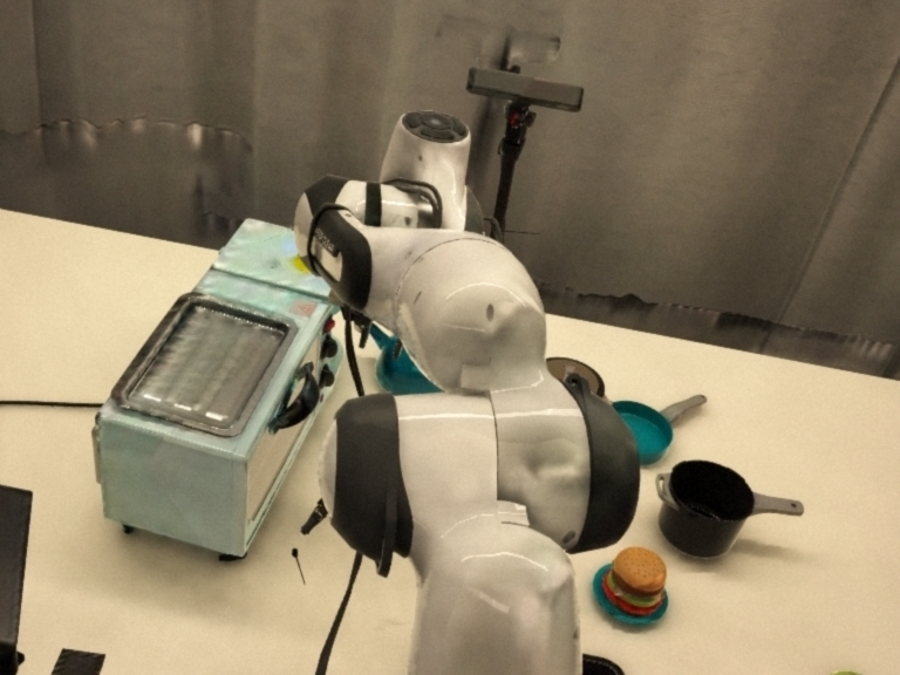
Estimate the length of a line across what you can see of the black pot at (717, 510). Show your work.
Real span ≈ 11.3 cm
Opposite edges: (703, 460), (739, 533)
Span in pixels = √((739 - 703)² + (533 - 460)²) = 81 px
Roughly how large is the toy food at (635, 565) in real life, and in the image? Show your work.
Real span ≈ 6.6 cm
Opposite edges: (616, 556), (665, 581)
Span in pixels = √((665 - 616)² + (581 - 556)²) = 55 px
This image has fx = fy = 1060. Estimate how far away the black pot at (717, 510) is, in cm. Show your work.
Depth = focal length × real span / span in pixels = 1060 × 11.3 / 81 = 147.9 cm
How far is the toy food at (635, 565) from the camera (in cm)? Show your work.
Depth = focal length × real span / span in pixels = 1060 × 6.6 / 55 = 127.2 cm
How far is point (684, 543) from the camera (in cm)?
142.0
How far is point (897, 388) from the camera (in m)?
1.797
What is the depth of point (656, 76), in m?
1.726
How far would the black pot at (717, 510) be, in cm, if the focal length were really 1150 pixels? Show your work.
Depth = focal length × real span / span in pixels = 1150 × 11.3 / 81 = 160.4 cm
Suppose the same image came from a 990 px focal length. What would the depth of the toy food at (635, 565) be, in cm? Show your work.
Depth = focal length × real span / span in pixels = 990 × 6.6 / 55 = 118.8 cm
